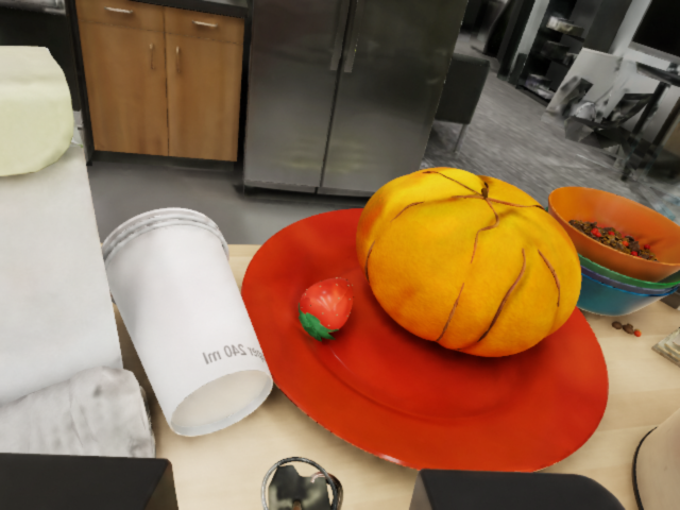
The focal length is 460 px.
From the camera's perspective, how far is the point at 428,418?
0.272 m

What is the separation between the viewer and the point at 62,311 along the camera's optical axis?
7.97 inches

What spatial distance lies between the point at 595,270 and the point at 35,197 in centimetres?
36.8

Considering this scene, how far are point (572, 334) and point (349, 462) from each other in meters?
0.196

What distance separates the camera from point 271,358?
0.891 ft

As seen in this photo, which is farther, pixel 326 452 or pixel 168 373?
pixel 326 452

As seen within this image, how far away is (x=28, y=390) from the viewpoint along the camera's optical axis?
0.218m

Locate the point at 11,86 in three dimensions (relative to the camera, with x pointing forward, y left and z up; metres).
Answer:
(0.156, 0.111, 0.057)

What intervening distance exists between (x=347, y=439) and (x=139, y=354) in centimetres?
11.8

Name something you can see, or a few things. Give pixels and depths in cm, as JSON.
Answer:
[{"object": "white cup", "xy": [208, 358], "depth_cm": 22.3}, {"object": "pumpkin", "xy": [507, 257], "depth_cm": 26.4}, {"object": "black clip", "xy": [302, 489], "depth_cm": 15.2}]

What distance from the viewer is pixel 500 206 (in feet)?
0.962

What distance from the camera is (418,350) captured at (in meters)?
0.326

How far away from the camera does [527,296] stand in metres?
0.265

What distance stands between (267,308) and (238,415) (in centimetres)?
7.4

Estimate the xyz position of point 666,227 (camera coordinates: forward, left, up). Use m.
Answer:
(0.412, -0.291, 0.024)

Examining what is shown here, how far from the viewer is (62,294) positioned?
0.649ft

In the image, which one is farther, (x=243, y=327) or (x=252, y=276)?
(x=252, y=276)

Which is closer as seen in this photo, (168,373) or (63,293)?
(63,293)
